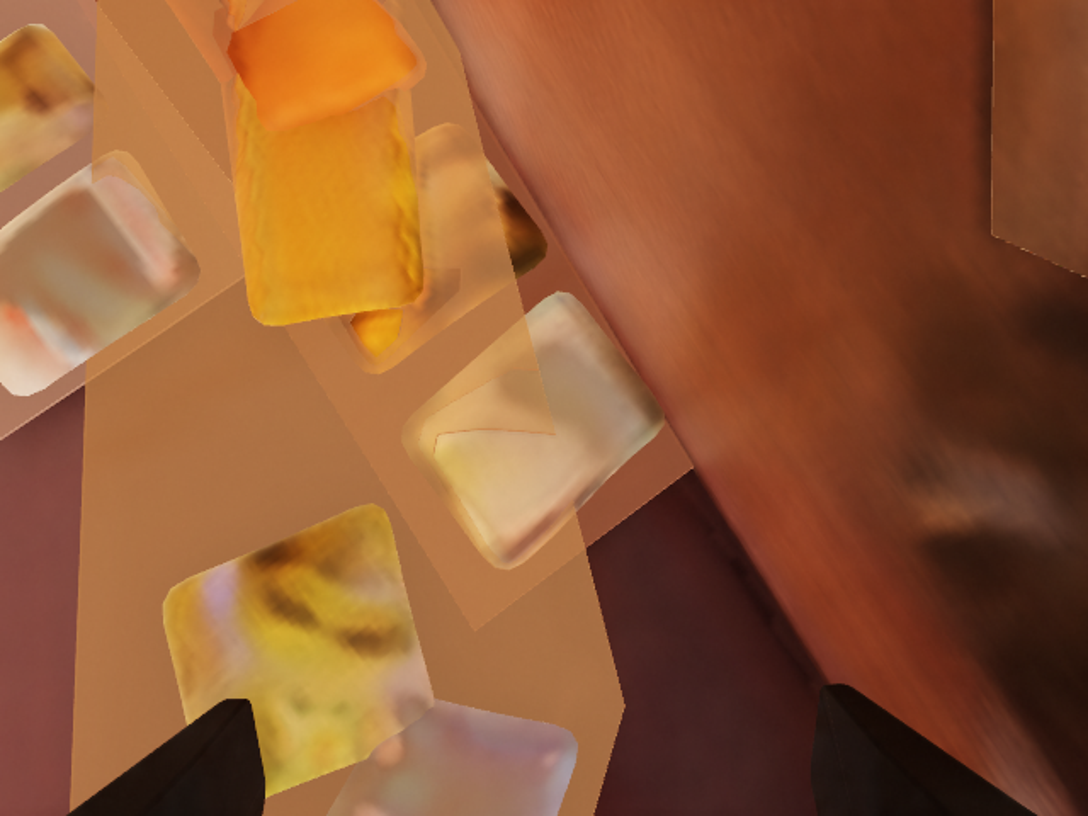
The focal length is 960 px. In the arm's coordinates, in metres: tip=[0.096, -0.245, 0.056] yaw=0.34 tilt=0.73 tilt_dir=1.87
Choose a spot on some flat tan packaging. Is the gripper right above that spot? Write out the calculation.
Flat tan packaging: pixel (595, 395)
Spot straight below the gripper: (529, 729)
Error right in the picture ≈ 0.012 m
Error up in the picture ≈ 0.052 m
Picture right, in the arm's axes = (cos(yaw), sin(yaw)) = (cos(0.34), sin(0.34)) = (0.943, 0.333)
Picture up, in the arm's axes = (-sin(yaw), cos(yaw)) = (-0.333, 0.943)
Move = error right * picture right + error up * picture up = 0.012 * (0.943, 0.333) + 0.052 * (-0.333, 0.943) = (-0.006, 0.053) m
Goal = tip + move = (0.096, -0.245) + (-0.006, 0.053) = (0.090, -0.192) m
Distance to move = sqrt((-0.006)^2 + 0.053^2) = 0.053 m
Lined up (within 0.02 m)? 0.053 >= 0.02, so no
